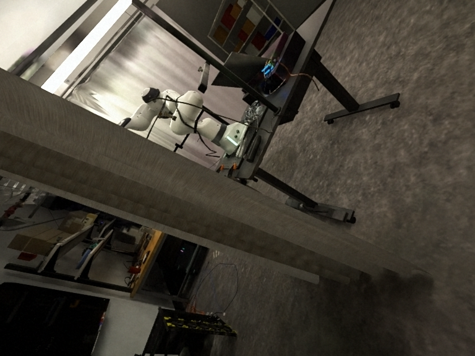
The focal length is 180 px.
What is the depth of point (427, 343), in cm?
74.1
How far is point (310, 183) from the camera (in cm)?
171.1
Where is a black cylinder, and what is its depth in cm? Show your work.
Location: (250, 156)
Edges: (247, 161), (260, 135)
Size in the image = √((260 − 247)² + (161 − 135)²) = 29 px
Real size ≈ 15.3 cm
Distance from the camera = focal length × real size ÷ size in the image = 180 × 15.3 ÷ 29 = 95.0 cm
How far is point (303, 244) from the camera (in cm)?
69.9
